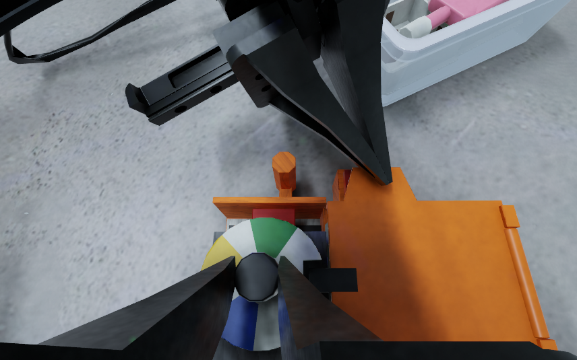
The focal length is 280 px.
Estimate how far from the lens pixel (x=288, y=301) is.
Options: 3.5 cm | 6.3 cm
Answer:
6.3 cm
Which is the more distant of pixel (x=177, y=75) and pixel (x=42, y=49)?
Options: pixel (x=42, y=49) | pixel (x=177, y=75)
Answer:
pixel (x=42, y=49)
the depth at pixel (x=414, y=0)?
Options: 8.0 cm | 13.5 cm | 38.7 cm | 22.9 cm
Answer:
22.9 cm
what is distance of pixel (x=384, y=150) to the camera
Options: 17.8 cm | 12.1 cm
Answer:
12.1 cm
